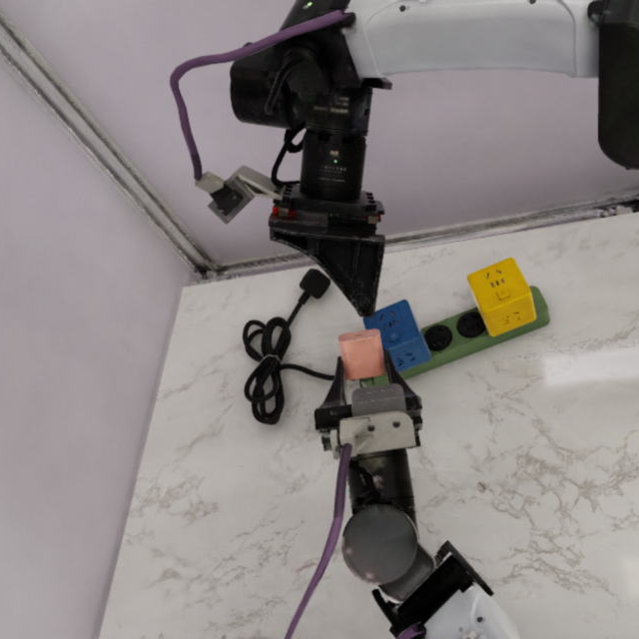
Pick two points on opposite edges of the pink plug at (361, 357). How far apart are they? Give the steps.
Real size ≈ 4.8 cm
Edge pixels: (358, 331), (365, 378)
Size in pixels = sqrt((365 - 358)^2 + (378 - 331)^2) = 48 px
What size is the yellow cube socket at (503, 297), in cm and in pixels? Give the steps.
Real size ≈ 8.2 cm
Edge pixels: (490, 265), (515, 328)
Size in pixels = sqrt((515 - 490)^2 + (328 - 265)^2) = 68 px
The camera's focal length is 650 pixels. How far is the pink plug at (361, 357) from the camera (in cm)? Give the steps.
Distance from the camera = focal length * real size / size in pixels = 650 * 4.8 / 48 = 65.0 cm
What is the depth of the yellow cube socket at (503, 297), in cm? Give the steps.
Distance from the camera = focal length * real size / size in pixels = 650 * 8.2 / 68 = 78.4 cm
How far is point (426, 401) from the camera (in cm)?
80.8
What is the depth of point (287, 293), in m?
0.98
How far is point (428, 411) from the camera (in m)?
0.80
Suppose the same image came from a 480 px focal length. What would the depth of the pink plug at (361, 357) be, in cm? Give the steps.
Distance from the camera = focal length * real size / size in pixels = 480 * 4.8 / 48 = 48.0 cm
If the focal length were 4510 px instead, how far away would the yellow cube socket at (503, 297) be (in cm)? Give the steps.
Distance from the camera = focal length * real size / size in pixels = 4510 * 8.2 / 68 = 543.9 cm
